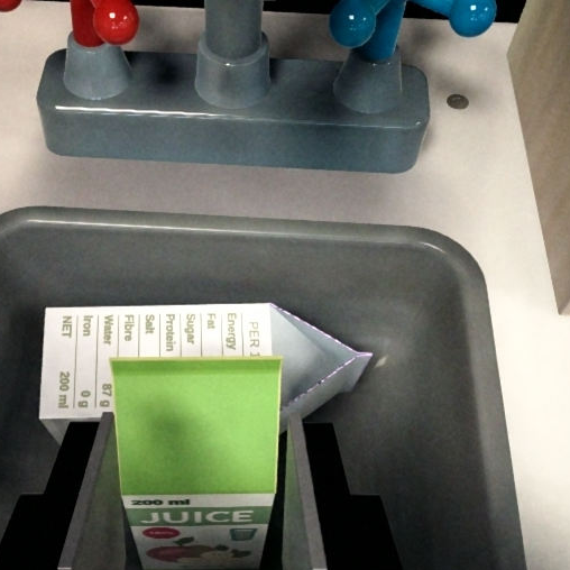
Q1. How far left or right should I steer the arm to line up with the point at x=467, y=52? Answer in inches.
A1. 3.8in right.

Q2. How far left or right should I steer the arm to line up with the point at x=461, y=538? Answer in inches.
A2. 2.7in right.

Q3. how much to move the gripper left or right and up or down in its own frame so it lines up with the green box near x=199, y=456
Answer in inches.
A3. 0.1in left, 0.6in down.

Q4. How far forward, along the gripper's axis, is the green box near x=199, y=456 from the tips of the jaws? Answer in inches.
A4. 1.2in.

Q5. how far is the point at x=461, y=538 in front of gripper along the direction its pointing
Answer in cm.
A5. 4.9cm.

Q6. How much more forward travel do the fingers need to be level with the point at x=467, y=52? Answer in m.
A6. 0.195m.

